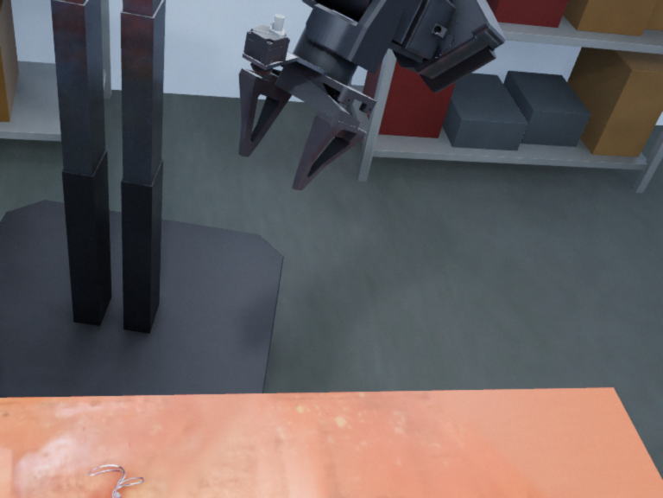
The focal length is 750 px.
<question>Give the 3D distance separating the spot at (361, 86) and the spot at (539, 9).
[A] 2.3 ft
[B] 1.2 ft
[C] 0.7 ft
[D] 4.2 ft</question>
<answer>A</answer>
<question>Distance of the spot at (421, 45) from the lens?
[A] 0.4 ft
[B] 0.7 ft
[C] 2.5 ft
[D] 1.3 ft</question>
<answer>C</answer>
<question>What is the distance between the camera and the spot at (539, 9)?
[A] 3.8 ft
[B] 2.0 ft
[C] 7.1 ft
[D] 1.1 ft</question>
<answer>C</answer>
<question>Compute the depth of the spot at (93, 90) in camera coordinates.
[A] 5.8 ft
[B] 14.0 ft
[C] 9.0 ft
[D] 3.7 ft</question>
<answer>D</answer>
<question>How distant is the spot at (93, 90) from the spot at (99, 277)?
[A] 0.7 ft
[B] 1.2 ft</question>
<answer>B</answer>
